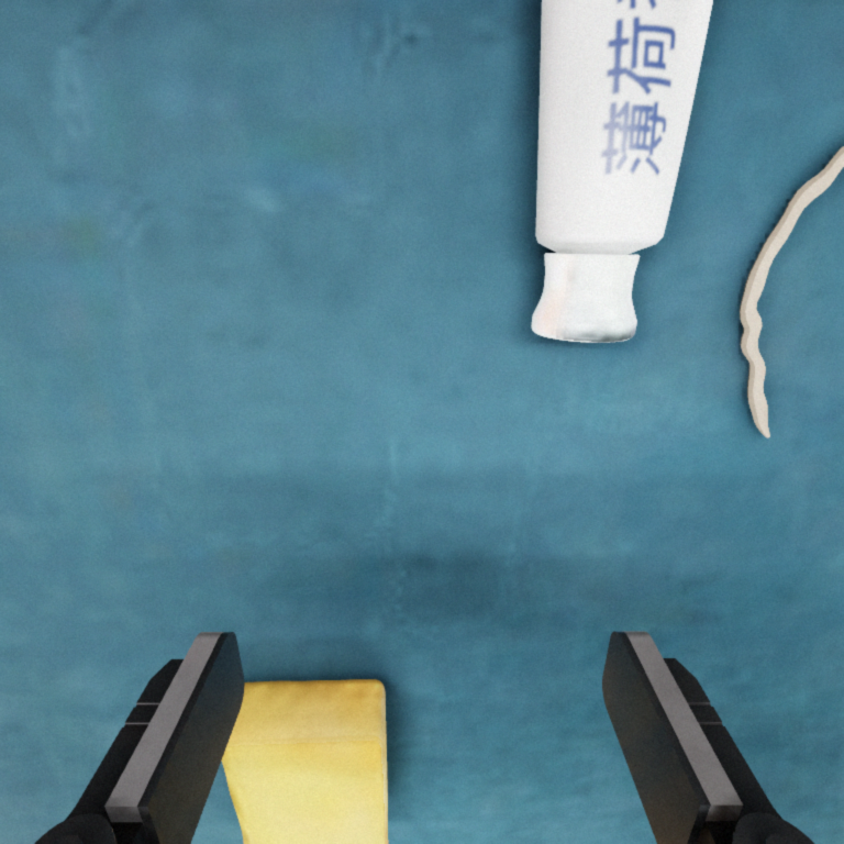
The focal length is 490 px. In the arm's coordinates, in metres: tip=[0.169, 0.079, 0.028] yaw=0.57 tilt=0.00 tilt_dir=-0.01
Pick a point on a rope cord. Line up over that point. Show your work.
Rope cord: pixel (824, 177)
Where the gripper would land: (422, 484)
Offset right in the image ≈ 0.118 m
Offset up in the image ≈ 0.106 m
Image right, in the arm's axes = (cos(yaw), sin(yaw)) = (cos(0.57), sin(0.57)) = (0.842, 0.540)
Image up, in the arm's axes = (-sin(yaw), cos(yaw)) = (-0.540, 0.842)
Move = offset right * image right + offset up * image up = 0.118 * (0.842, 0.540) + 0.106 * (-0.540, 0.842) = (0.042, 0.153) m
Goal = tip + move = (0.169, 0.079) + (0.042, 0.153) = (0.211, 0.232) m
Distance to move = sqrt(0.042^2 + 0.153^2) = 0.159 m
Lined up before moving (within 0.02 m)? 0.159 >= 0.02, so no
